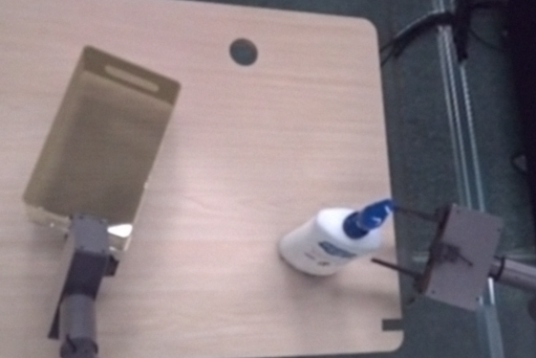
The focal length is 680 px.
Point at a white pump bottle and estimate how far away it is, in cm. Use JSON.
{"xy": [323, 232], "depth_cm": 93.3}
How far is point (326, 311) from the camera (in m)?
1.115
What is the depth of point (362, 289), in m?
1.139
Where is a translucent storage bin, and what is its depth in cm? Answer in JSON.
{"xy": [109, 128], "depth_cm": 95.6}
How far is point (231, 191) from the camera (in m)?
1.103
